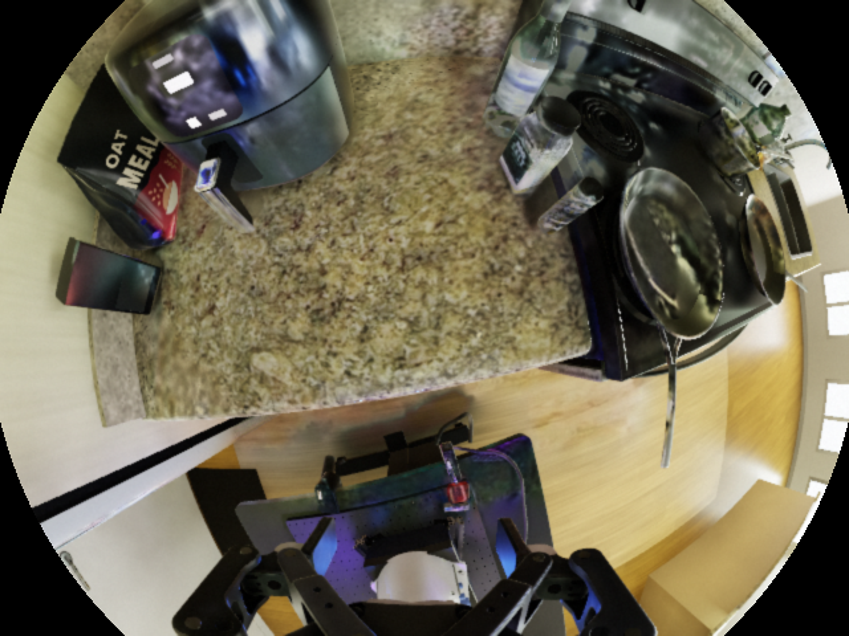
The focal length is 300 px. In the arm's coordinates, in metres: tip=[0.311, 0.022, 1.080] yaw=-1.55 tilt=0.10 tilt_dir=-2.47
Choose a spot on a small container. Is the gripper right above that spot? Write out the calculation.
Small container: at (524, 163)
Spot straight below the gripper: (406, 360)
Error right in the picture ≈ 0.155 m
Error up in the picture ≈ 0.346 m
Picture right, in the arm's axes = (cos(yaw), sin(yaw)) = (cos(-1.55), sin(-1.55)) = (0.021, -1.000)
Picture up, in the arm's axes = (-sin(yaw), cos(yaw)) = (1.000, 0.021)
Move = error right × picture right + error up × picture up = 0.155 × (0.021, -1.000) + 0.346 × (1.000, 0.021) = (0.349, -0.148) m
Goal = tip + move = (0.311, 0.022) + (0.349, -0.148) = (0.660, -0.126) m
Distance to move = √(0.349² + (-0.148)²) = 0.379 m
Lined up (within 0.02 m)? 0.379 ≥ 0.02, so no
